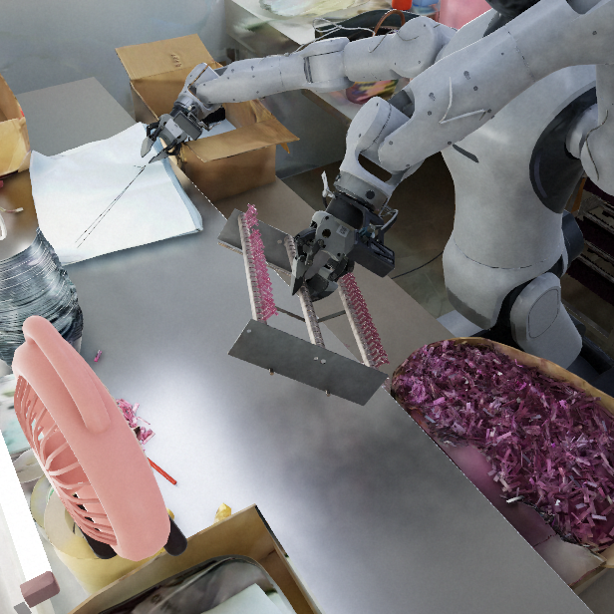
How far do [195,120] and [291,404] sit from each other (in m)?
0.792

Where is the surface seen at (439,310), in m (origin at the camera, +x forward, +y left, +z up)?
(2.599, -0.526, -0.014)

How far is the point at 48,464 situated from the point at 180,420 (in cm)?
48.9

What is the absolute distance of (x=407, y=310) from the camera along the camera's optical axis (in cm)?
147.5

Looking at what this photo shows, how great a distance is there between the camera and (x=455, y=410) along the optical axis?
108.0cm

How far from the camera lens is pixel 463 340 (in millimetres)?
1242

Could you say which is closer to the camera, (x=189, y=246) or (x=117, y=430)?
(x=117, y=430)

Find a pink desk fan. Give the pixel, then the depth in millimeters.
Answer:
(104,463), 534 millimeters

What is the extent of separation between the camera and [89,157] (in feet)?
5.323

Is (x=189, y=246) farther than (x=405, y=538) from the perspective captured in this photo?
Yes

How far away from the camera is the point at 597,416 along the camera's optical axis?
1100 millimetres

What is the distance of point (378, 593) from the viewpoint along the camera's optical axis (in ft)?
2.830

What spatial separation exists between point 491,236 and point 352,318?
0.491 meters

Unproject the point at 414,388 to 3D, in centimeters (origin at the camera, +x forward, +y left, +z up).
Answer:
(113.8, -18.7, -14.2)

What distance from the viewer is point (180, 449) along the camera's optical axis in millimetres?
1024

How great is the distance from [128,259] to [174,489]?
57.3cm

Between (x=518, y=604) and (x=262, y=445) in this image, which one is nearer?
(x=518, y=604)

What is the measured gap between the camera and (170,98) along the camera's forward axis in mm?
1971
